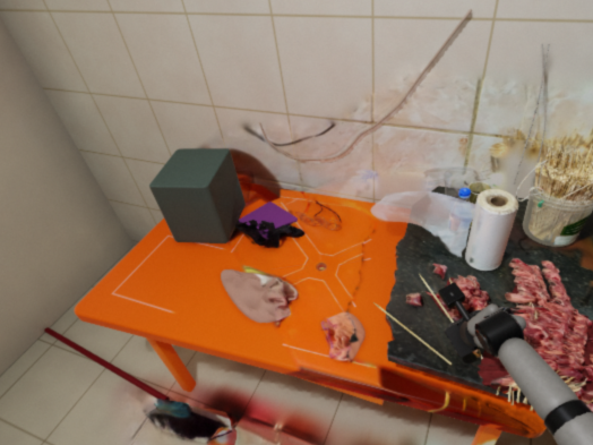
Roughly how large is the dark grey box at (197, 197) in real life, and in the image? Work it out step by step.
True size ~ 32.9 cm
Edges: (197, 148), (197, 243)
Size in pixels = 243 - 148 = 95 px
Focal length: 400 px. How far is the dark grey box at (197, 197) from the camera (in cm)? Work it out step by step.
Depth = focal length * true size / size in pixels = 400 * 32.9 / 95 = 138.5 cm
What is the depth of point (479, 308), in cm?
97.8
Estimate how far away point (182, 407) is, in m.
1.58
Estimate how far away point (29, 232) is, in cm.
187.5
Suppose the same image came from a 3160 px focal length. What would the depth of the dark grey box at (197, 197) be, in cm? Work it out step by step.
Depth = focal length * true size / size in pixels = 3160 * 32.9 / 95 = 1094.4 cm
